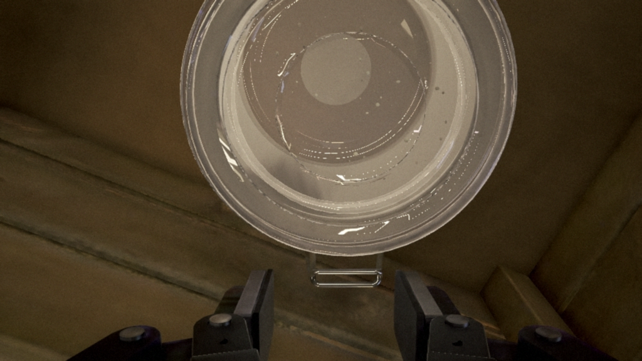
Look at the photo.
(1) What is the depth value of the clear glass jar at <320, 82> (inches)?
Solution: 4.9in
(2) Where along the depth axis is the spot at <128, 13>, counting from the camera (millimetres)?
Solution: 215mm
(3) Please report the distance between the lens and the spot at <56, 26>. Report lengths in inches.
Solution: 8.5in
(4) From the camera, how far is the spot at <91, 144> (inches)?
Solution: 9.1in
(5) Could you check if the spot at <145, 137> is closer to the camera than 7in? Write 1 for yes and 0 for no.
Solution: 0
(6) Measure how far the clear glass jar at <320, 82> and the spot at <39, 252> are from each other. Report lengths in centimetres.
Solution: 10.6cm
